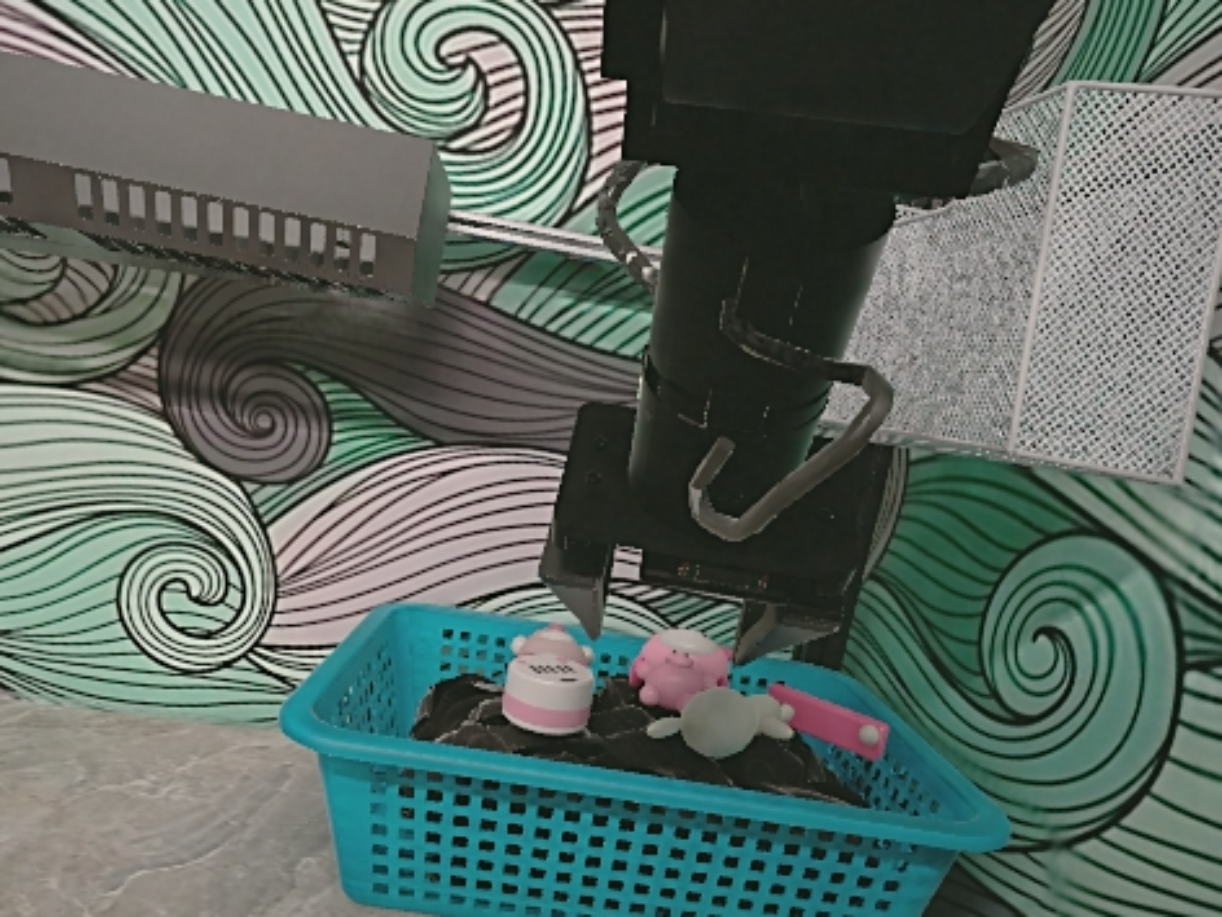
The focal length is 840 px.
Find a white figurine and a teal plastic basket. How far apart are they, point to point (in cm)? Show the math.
White figurine: at (723, 711), depth ≈ 42.5 cm
Teal plastic basket: at (389, 687), depth ≈ 56.6 cm
Offset across the image ≈ 19.7 cm
Depth offset = 56.6 - 42.5 = 14.1 cm
Distance = √(offset across the image² + depth offset²) = √(19.7² + 14.1²) = 24.2 cm
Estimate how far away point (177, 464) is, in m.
0.619
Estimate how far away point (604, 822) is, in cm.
42.1
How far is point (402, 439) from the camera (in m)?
0.627
